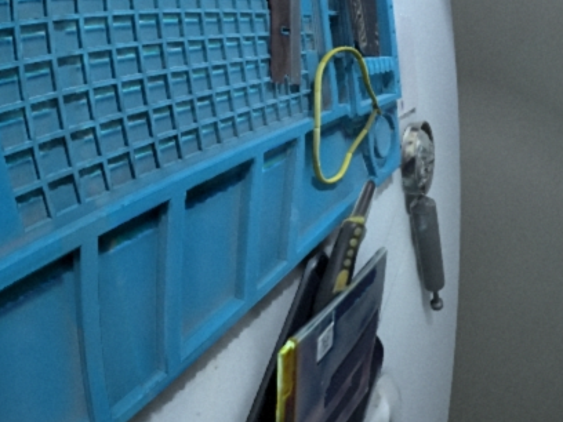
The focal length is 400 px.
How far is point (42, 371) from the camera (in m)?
0.060
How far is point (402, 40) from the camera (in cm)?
26.0
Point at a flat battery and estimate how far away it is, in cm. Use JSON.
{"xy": [337, 385], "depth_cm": 16.1}
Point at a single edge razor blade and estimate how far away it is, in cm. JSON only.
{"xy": [287, 10], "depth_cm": 13.8}
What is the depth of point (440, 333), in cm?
43.8
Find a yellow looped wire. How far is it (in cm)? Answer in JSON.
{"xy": [319, 68], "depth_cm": 15.5}
